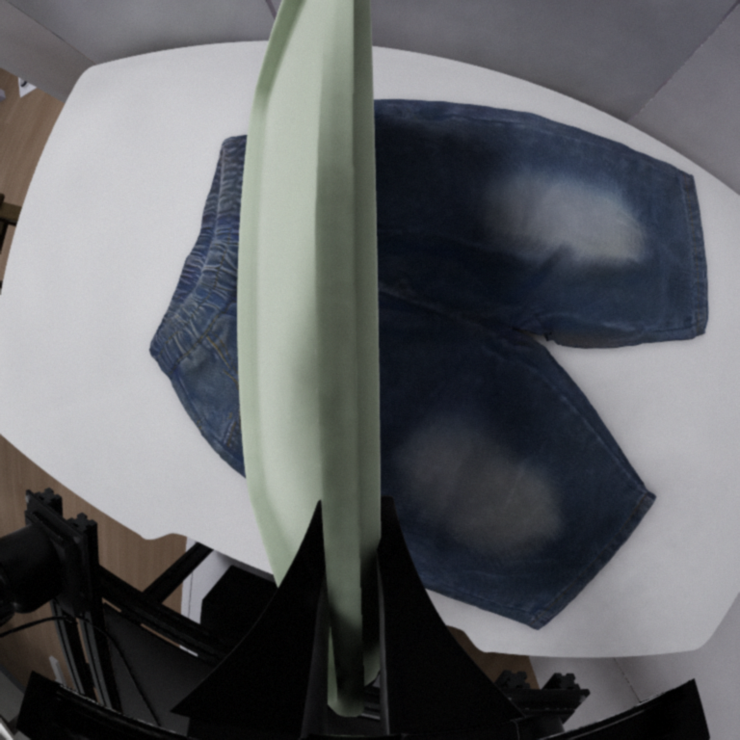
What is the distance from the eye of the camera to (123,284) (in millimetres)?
337

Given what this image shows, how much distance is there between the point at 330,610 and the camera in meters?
0.075

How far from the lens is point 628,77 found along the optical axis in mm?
222

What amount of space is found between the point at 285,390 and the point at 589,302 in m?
0.267

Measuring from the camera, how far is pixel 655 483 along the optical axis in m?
0.295

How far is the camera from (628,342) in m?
0.287

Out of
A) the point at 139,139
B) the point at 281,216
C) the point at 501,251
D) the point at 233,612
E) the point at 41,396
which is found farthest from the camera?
the point at 233,612

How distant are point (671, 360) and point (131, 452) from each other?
572 mm

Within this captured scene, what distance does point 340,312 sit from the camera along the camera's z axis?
69 millimetres

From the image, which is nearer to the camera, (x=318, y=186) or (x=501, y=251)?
(x=318, y=186)

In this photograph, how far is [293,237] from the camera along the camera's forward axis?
0.161 metres

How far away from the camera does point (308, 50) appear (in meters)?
0.144

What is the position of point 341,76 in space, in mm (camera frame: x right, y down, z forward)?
(-6, -65, 65)

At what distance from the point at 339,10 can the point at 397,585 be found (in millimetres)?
141

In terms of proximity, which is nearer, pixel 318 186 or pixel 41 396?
pixel 318 186

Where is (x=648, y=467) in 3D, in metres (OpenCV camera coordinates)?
(0.280, 0.098, 0.295)

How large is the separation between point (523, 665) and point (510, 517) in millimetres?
1312
